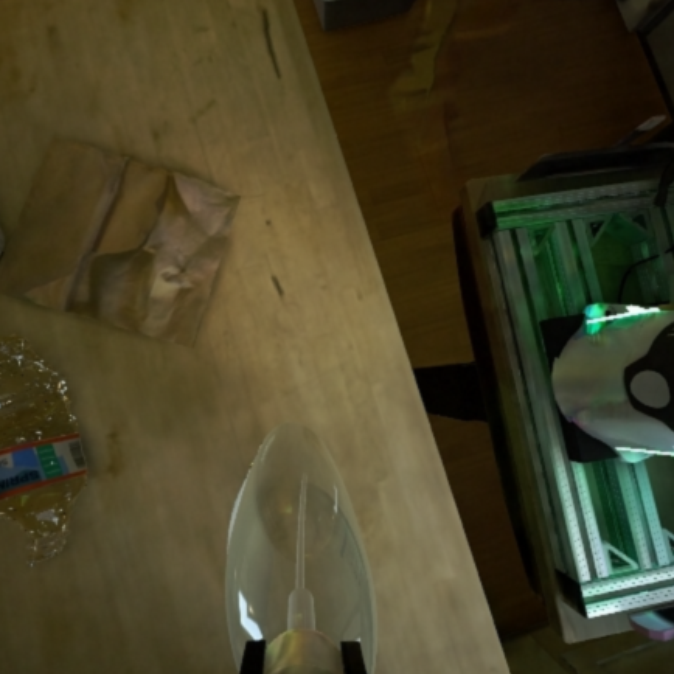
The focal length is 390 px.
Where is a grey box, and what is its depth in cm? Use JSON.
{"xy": [347, 6], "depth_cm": 130.6}
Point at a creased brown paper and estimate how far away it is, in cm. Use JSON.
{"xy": [126, 210], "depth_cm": 38.3}
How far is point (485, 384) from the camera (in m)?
0.574
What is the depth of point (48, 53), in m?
0.403
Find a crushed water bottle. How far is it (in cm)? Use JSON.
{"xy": [24, 479], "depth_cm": 31.0}
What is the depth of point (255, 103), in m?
0.407
